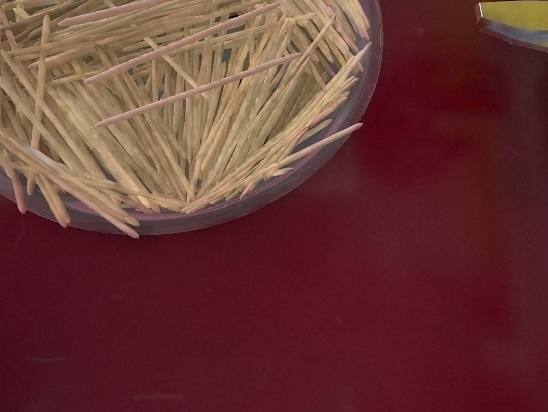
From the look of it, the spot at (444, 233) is 9.6 centimetres from the camera.
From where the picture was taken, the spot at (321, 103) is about 8.5 centimetres away.
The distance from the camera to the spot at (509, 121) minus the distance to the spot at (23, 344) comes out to 2.4 centimetres.
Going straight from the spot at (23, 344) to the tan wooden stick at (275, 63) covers 11.9 centimetres.
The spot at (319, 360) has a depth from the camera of 8.6 centimetres.
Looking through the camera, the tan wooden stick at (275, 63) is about 7.9 centimetres away.
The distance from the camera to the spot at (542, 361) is 9.0 centimetres.
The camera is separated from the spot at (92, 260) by 8.7 centimetres.
